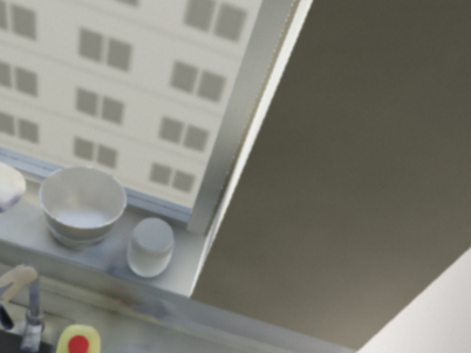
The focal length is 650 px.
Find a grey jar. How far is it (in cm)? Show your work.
Location: (148, 232)
Edges: (128, 247), (173, 247)
Apparent span = 173 - 128 = 45 px
True span ~ 10.3 cm
Depth = focal length * true span / apparent span = 650 * 10.3 / 45 = 148.8 cm
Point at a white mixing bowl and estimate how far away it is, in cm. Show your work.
Location: (84, 203)
Edges: (41, 203), (126, 203)
Apparent span = 126 - 41 = 85 px
True span ~ 19.9 cm
Depth = focal length * true span / apparent span = 650 * 19.9 / 85 = 152.2 cm
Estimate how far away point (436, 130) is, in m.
0.999
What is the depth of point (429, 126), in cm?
99.4
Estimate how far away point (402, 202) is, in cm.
115.3
